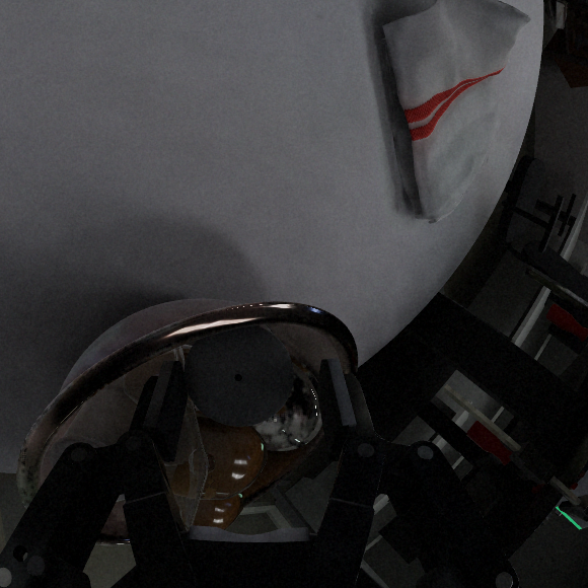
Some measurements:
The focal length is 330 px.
Question: Give the horizontal offset in the image from the fingertips to the red striped towel @ x=423, y=50. Give it in mm.
Answer: Right by 103mm.

Question: How far left or right of the fingertips is pixel x=421, y=295 (mm)?
Answer: Right by 197mm.

Question: Is pixel x=348, y=147 less than 80mm away from the gripper tips or not? (Y/N)
Answer: N.

Question: up or down in the picture so the gripper points at the red striped towel @ x=423, y=50
Answer: Up.

